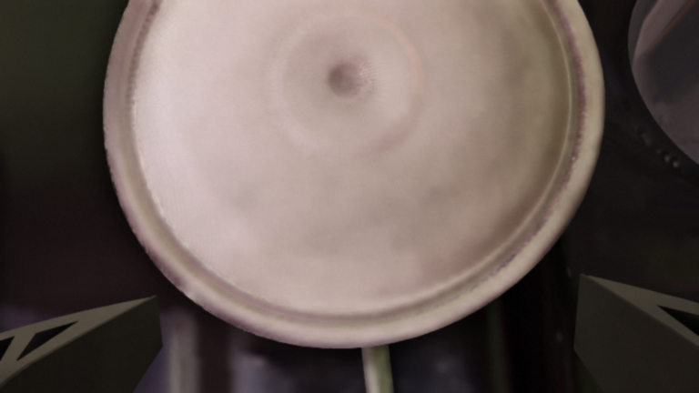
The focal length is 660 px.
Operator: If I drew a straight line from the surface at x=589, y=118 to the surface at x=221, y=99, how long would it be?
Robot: 7.4 cm
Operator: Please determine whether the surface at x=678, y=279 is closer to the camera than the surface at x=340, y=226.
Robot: No
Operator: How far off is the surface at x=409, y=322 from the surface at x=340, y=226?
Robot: 2.4 cm
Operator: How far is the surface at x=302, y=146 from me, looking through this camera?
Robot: 12.7 cm
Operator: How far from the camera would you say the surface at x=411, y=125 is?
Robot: 12.7 cm
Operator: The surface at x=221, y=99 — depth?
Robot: 13.0 cm
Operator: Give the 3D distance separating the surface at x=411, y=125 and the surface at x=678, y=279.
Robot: 13.1 cm
